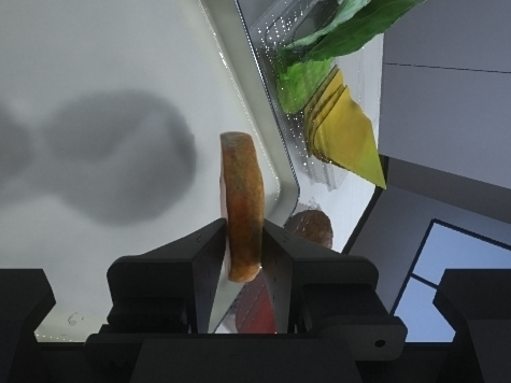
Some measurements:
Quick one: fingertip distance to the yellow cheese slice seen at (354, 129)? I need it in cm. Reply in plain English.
Distance from the claw tips to the yellow cheese slice seen at (354, 129) is estimated at 24.2 centimeters.

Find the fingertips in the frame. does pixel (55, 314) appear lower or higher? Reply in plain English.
In the frame, pixel (55, 314) appears lower than the fingertips.

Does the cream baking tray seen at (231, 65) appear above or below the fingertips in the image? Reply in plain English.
The cream baking tray seen at (231, 65) appears above the fingertips in the image.

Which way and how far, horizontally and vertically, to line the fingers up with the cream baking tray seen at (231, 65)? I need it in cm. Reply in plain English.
The in-plane displacement between the gripper axis and the cream baking tray seen at (231, 65) amounts to 0.8 centimeters to the left and 8.9 centimeters up.

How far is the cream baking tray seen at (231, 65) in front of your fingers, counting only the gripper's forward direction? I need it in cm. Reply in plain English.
Ignoring sideways offset, the cream baking tray seen at (231, 65) is ahead of the fingertips along the tool axis by 10.5 centimeters.

